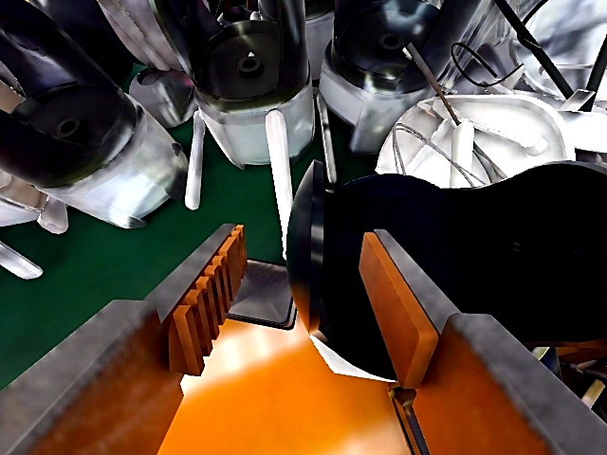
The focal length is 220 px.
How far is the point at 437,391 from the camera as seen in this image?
0.113 ft

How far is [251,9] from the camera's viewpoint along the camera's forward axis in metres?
0.300

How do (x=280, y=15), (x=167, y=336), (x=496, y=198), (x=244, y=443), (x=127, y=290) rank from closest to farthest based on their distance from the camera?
(x=167, y=336), (x=496, y=198), (x=280, y=15), (x=244, y=443), (x=127, y=290)

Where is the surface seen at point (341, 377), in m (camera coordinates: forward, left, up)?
(0.164, -0.029, -0.112)

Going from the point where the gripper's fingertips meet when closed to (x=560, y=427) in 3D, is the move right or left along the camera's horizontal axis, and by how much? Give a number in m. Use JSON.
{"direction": "right", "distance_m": 0.023}

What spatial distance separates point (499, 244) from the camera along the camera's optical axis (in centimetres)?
9.3

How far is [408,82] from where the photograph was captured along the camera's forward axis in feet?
0.559

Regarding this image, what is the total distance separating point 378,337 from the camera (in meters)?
0.108

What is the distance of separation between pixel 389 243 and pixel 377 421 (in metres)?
0.164

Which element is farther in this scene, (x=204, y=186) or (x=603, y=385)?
(x=204, y=186)

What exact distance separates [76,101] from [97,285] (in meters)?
0.165

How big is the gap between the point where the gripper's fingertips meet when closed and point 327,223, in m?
0.058

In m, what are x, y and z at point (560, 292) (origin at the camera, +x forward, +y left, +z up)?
(0.069, -0.081, -0.020)

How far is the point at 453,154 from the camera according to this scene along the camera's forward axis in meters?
0.149

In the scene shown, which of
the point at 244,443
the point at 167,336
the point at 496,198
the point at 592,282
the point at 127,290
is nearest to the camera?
the point at 167,336

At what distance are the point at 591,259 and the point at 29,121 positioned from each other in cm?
34.6

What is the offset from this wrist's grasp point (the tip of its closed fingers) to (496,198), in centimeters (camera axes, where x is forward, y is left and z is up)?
(2.0, -8.1, 1.9)

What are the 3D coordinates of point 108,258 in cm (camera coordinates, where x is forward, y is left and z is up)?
(21.7, 19.3, -3.0)

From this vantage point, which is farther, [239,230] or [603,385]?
[603,385]

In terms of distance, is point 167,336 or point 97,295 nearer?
point 167,336

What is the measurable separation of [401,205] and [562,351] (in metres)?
0.173

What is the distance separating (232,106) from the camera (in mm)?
173

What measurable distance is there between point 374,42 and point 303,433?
12.55 inches

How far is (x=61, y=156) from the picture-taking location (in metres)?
0.147

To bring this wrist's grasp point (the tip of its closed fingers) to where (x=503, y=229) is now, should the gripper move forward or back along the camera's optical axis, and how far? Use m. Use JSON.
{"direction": "forward", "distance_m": 0.018}

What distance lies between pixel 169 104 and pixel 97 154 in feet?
0.408

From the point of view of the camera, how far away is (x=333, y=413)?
15.8 centimetres
